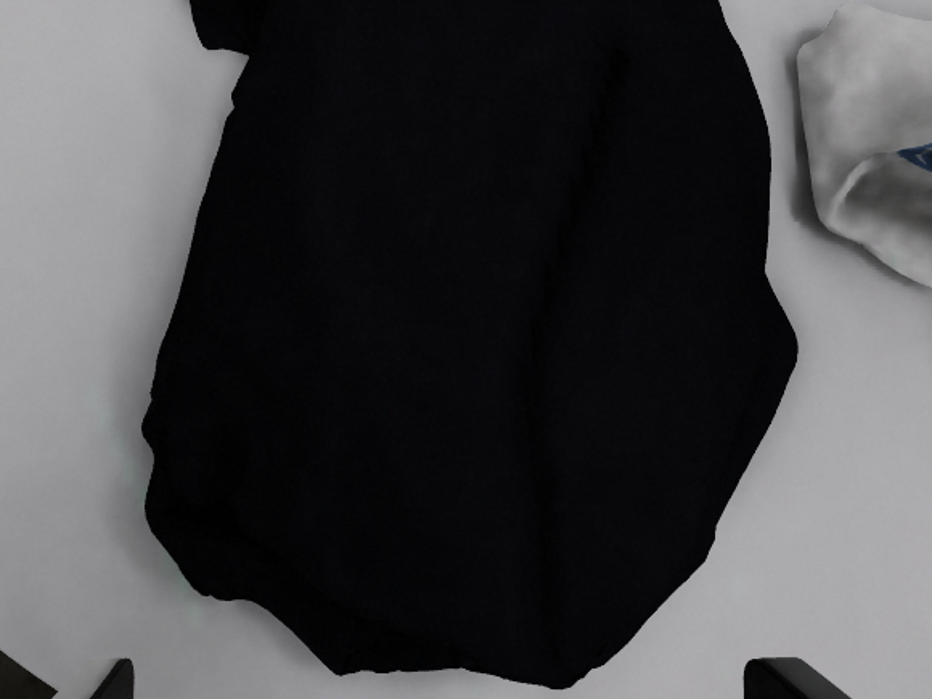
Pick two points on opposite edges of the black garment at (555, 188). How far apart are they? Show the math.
True size ≈ 19.0 cm
Endpoints: (206, 190), (769, 187)
Size in pixels = √((769 − 206)² + (190 − 187)²) = 563 px
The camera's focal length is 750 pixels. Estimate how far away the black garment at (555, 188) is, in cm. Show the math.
Depth = focal length × true size ÷ size in pixels = 750 × 19.0 ÷ 563 = 25.3 cm
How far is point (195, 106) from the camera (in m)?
0.314
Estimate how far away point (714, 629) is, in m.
0.305
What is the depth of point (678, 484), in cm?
23.5
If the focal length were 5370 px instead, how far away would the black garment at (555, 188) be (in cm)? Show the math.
Depth = focal length × true size ÷ size in pixels = 5370 × 19.0 ÷ 563 = 181.2 cm
